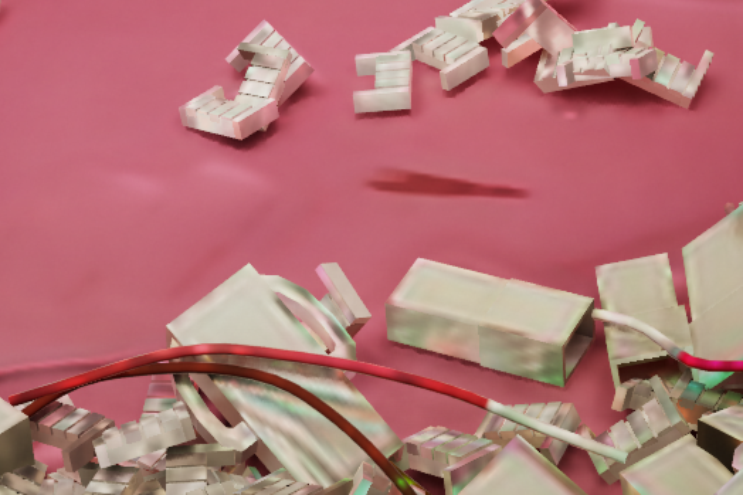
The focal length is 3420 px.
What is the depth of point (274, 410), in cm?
39.5
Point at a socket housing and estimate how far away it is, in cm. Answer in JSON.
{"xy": [511, 308], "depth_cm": 41.6}
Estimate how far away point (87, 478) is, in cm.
39.7
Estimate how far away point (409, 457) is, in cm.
39.9
